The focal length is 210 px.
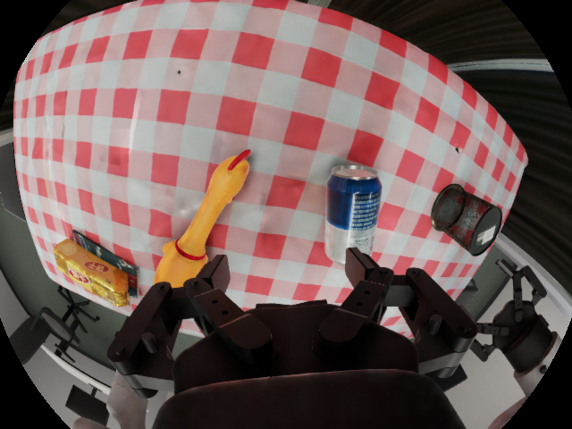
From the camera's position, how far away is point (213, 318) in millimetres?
65

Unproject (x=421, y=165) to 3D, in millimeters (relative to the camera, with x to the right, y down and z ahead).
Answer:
(196, -70, 253)

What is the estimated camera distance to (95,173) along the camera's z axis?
8.55 inches

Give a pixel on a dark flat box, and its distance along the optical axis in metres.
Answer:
(115,262), 0.278 metres

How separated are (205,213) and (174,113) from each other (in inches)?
4.97

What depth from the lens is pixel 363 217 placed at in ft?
0.687

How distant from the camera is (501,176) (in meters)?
0.266

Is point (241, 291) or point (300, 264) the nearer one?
point (300, 264)

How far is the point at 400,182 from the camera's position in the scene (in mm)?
263

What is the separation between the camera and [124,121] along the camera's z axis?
199 mm

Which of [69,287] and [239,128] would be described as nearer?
[239,128]

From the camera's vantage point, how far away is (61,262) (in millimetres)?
214

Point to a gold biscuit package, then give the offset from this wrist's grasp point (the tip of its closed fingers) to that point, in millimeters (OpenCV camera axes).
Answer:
(114, 282), offset (-286, 80, 103)

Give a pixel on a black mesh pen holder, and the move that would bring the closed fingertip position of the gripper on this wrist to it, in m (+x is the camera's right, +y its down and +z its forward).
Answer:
(480,229), offset (0.267, -0.014, 0.049)

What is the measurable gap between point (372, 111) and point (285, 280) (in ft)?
0.894

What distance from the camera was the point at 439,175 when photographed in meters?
0.261

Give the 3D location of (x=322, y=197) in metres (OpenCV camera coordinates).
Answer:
(0.046, -0.021, 0.265)

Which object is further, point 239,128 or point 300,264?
point 300,264

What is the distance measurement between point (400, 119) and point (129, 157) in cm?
36.2

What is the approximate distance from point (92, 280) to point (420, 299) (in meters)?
0.419
